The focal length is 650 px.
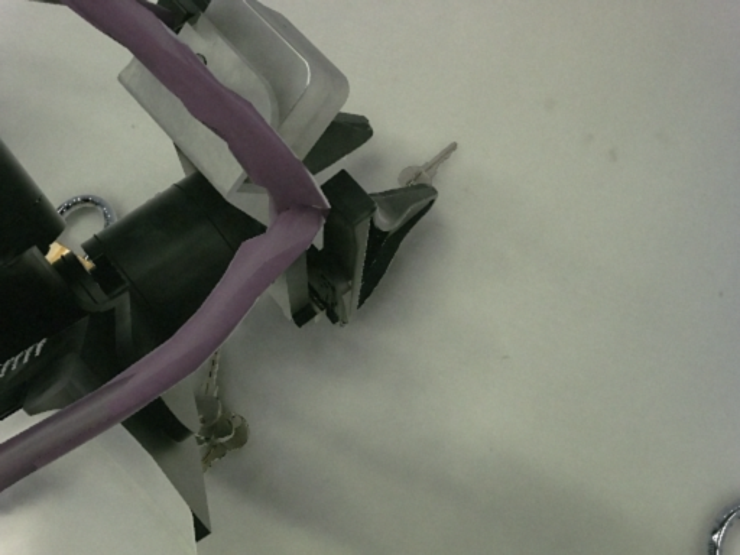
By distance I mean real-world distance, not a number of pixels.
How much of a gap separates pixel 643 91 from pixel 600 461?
0.214 metres

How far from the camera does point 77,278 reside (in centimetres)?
23.1

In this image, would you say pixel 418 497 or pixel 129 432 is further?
pixel 418 497

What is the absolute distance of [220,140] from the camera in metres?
0.182

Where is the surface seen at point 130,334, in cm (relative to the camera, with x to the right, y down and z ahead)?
(-6.8, 1.6, 18.5)

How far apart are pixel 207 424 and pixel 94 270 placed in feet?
0.365

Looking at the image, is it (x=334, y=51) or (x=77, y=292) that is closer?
(x=77, y=292)

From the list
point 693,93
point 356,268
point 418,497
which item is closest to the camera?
point 356,268

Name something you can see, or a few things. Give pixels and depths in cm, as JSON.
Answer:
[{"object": "small brass padlock", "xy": [99, 204], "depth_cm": 36.3}, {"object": "small silver key", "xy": [416, 174], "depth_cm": 35.0}]

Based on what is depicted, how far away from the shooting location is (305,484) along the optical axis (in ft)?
1.046

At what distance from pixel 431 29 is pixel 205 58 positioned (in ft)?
0.835

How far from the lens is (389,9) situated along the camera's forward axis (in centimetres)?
41.0

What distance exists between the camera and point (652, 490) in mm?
308

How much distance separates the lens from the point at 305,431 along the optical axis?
327 mm

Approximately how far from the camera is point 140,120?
394 millimetres

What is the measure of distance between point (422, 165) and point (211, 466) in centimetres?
19.8

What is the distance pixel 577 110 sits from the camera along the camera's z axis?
37.8cm

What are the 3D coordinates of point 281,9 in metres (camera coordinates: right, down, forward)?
(-0.057, -0.172, 0.415)
